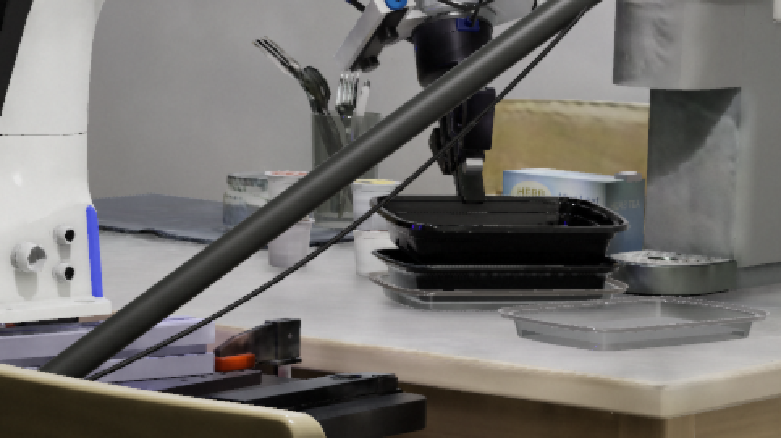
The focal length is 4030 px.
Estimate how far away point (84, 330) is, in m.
3.19
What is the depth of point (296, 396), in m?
3.17
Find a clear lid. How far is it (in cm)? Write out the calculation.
Location: (655, 325)
Edge pixels: (517, 331), (769, 313)
Size in the image = √((769 - 517)² + (331 - 313)²) = 253 px
Actual size ≈ 23.1 cm
Distance = focal length · actual size / size in the image = 4030 · 23.1 / 253 = 368.0 cm
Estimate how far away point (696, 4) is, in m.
3.71
